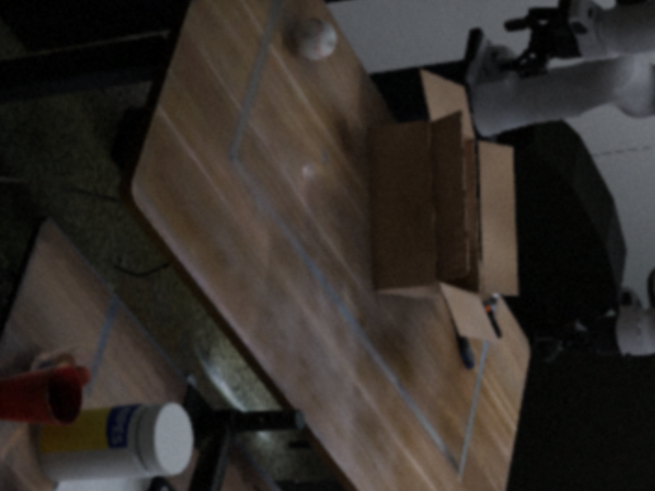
The camera sees the white wipes canister @ <114, 447> at a depth of 3.0 m.
Depth-wise, of the red cup @ <25, 404> and the brown cardboard box @ <423, 255>, the nearer is the red cup.
A string stretched from the white wipes canister @ <114, 447> to the ball @ <319, 43> would measure 0.9 m.
Measured point to point, the red cup @ <25, 404> and the brown cardboard box @ <423, 255> are 1.1 m apart.
